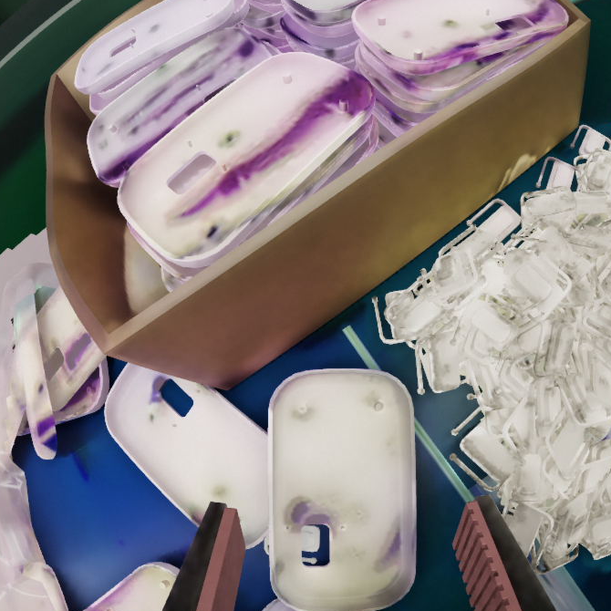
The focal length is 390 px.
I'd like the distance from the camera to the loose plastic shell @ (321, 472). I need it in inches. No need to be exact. 5 inches.
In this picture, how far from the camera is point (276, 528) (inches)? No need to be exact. 5 inches.
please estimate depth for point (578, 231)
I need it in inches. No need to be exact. 5 inches.
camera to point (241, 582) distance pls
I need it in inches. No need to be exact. 5 inches.
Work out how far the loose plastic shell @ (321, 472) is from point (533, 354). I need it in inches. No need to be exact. 3 inches.
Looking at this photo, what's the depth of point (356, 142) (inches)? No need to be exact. 4 inches.
